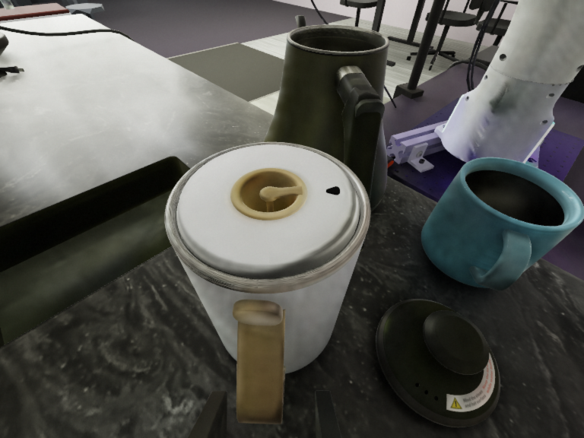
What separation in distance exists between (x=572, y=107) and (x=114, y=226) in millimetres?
1216

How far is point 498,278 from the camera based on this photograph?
17.6 centimetres

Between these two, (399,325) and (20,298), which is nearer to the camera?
(399,325)

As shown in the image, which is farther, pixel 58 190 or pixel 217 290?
pixel 58 190

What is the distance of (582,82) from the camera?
2.488 ft

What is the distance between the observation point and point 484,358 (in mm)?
156

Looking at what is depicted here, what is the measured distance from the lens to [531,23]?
13.67 inches

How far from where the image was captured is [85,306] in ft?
0.709

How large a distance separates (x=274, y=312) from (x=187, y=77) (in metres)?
0.610

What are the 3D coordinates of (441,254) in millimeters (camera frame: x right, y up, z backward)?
(131, -31, -228)

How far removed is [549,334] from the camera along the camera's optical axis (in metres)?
0.207

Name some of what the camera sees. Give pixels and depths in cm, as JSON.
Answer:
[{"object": "white lidded container", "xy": [296, 328], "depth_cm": 12.2}, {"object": "blue mug", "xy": [494, 201], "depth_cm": 24.3}]

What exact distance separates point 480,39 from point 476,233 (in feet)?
1.507

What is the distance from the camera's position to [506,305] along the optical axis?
0.223 metres

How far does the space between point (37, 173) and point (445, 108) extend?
34.19 inches

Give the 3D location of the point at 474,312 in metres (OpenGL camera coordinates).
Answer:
(0.153, -0.078, -0.219)

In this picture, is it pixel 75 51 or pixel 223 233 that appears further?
pixel 75 51

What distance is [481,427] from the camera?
0.549ft
